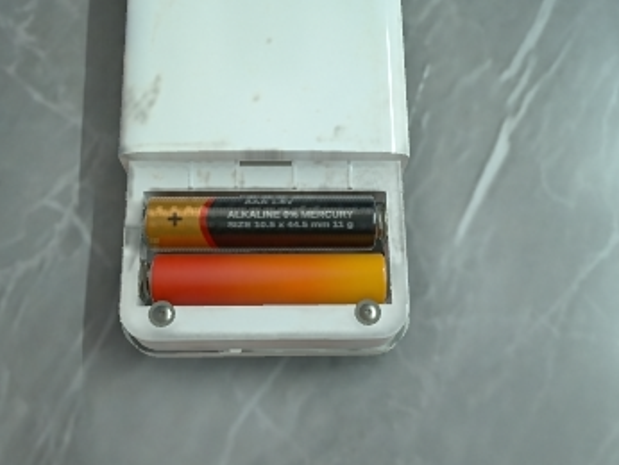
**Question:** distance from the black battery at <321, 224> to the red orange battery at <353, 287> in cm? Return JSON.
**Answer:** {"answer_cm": 1.3}

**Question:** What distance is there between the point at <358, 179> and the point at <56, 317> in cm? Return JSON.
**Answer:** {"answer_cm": 6.4}

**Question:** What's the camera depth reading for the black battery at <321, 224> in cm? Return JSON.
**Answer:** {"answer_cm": 13.1}

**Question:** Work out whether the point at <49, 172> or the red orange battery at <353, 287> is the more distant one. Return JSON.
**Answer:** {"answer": "point at <49, 172>"}

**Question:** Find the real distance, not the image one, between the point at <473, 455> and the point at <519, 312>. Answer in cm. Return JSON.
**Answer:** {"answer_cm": 3.1}

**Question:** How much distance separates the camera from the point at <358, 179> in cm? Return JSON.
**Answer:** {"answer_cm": 13.7}

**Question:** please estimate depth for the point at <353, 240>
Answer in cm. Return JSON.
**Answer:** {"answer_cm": 13.2}

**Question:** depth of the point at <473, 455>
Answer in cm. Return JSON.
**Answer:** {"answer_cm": 13.3}

